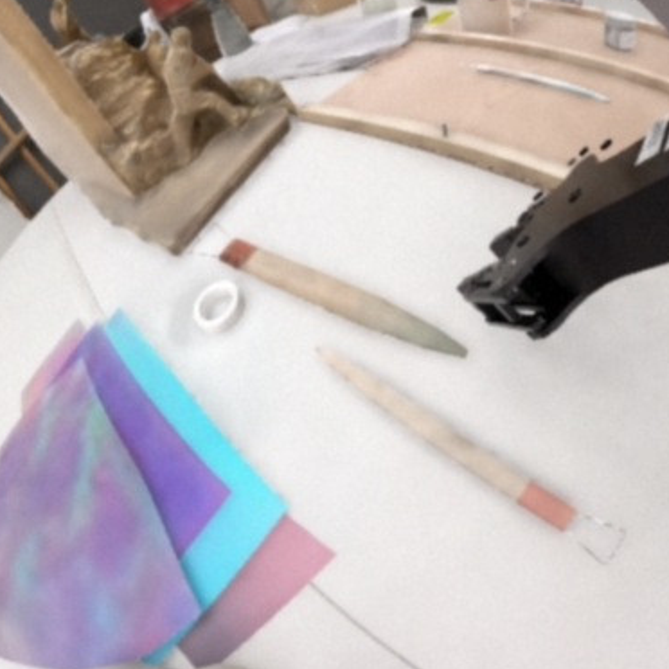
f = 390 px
<question>What distance is there between the golden-brown sculpted model seen at 112,137 and the purple iridescent sheet seen at 58,563? A rough figure will do. Reply in plain English.</question>
<answer>It's about 18 inches.</answer>
<question>Is the golden-brown sculpted model seen at 112,137 in front of the white tape roll seen at 202,313, as seen from the camera?</question>
<answer>no</answer>
<question>I'd like the distance from the camera to the white mug seen at 484,6. A rough figure will do. Reply in plain English.</question>
<answer>The depth is 16 inches.</answer>
